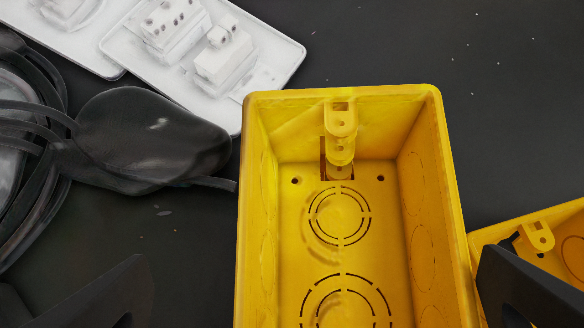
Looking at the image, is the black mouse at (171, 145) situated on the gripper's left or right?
left
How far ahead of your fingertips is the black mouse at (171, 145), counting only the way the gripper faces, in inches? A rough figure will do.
around 4 in
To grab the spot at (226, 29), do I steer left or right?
left
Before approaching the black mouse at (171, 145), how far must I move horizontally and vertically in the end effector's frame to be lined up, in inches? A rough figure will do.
3 in left, 1 in down
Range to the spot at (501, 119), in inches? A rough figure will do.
around 10 in
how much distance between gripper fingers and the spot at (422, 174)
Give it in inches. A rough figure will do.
around 2 in
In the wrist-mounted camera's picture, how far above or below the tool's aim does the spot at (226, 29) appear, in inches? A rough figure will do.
1 in up
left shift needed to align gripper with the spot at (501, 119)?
no
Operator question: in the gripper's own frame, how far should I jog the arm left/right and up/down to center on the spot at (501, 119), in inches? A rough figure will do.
5 in right, 1 in down
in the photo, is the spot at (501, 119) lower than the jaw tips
no
